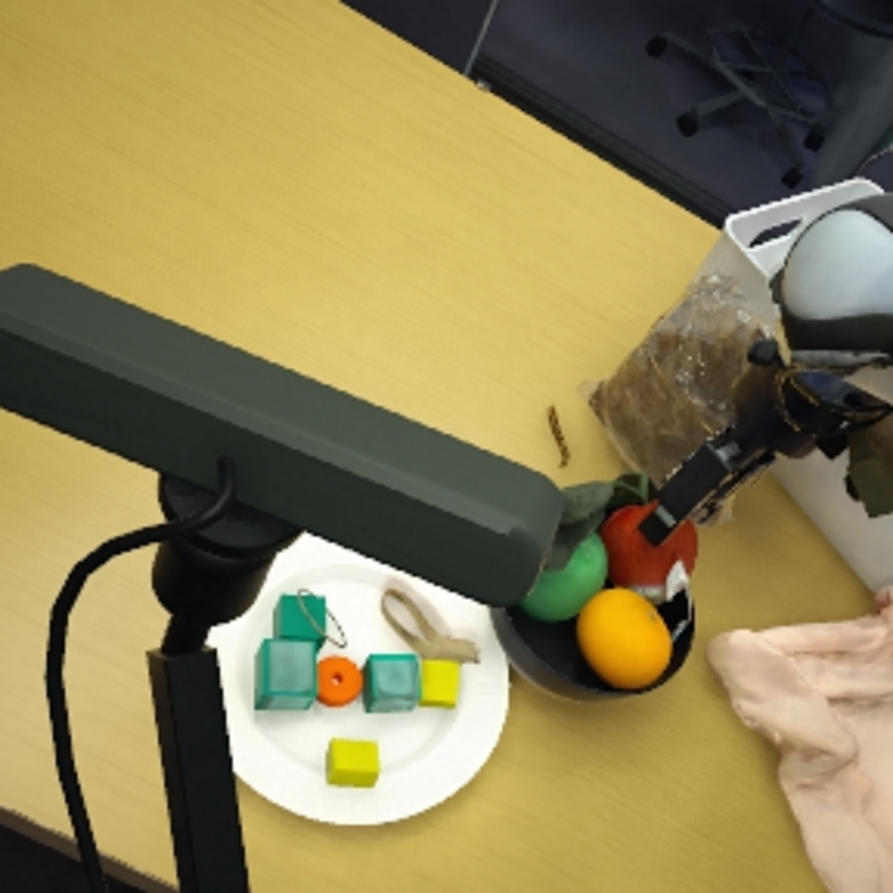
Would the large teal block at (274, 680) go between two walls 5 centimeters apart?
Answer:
yes
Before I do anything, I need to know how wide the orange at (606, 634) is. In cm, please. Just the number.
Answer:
6.8
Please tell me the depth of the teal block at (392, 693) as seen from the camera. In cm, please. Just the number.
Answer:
73.7
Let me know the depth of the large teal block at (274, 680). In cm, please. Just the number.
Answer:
70.4
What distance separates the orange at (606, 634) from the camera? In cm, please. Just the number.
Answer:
78.0
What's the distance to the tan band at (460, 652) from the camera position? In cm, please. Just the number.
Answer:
78.9
